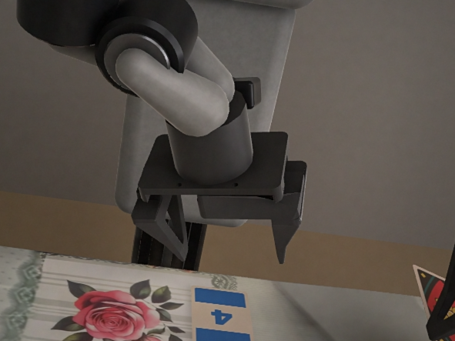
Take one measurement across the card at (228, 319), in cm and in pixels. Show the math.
Physical size ≈ 5.4 cm
Edges: (191, 319), (250, 319)
Size in pixels = 250 - 191 = 59 px
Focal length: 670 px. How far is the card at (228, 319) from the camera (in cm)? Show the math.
Distance = focal length × physical size / size in pixels = 670 × 5.4 / 59 = 61.3 cm
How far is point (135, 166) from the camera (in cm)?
77.9
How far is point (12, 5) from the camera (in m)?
2.05
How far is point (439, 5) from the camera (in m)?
2.06
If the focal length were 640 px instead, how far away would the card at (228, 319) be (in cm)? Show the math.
Distance = focal length × physical size / size in pixels = 640 × 5.4 / 59 = 58.6 cm
